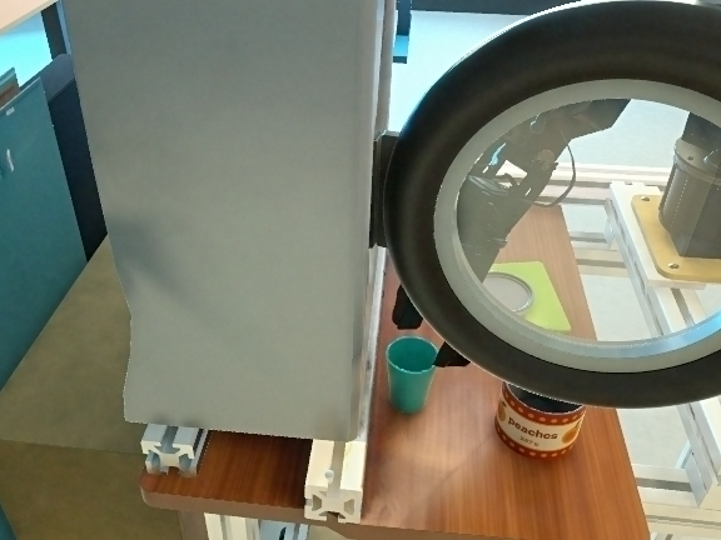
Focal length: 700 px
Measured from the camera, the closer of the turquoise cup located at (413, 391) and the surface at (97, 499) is the turquoise cup located at (413, 391).
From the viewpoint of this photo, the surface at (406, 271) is 43.2 cm away.
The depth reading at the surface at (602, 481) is 52.8 cm.
